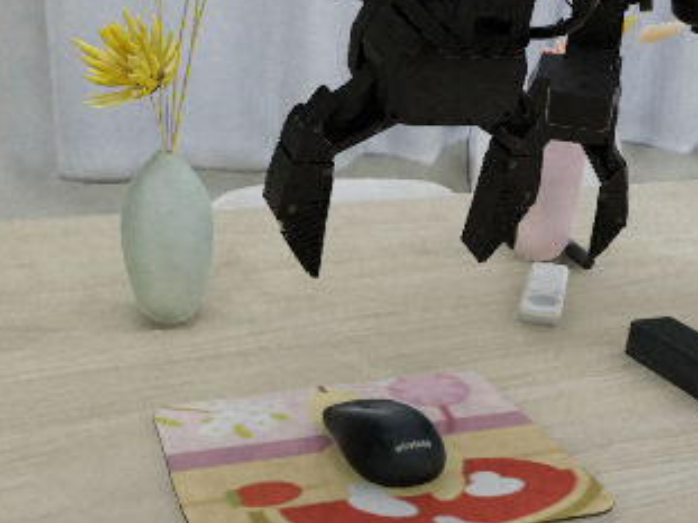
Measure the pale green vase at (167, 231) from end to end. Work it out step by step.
Physical span ≈ 13.8 cm
Opposite edges: (167, 153), (167, 323)
Span in the image = 323 - 153 = 170 px
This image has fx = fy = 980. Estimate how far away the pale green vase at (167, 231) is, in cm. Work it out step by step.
Distance from the camera = focal length · physical span / span in the image = 980 · 13.8 / 170 = 79.6 cm
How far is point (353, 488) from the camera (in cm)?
60.7
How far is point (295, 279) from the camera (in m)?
0.93
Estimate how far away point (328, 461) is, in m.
0.63
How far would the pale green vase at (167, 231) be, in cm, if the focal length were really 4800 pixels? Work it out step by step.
Distance from the camera = focal length · physical span / span in the image = 4800 · 13.8 / 170 = 389.6 cm
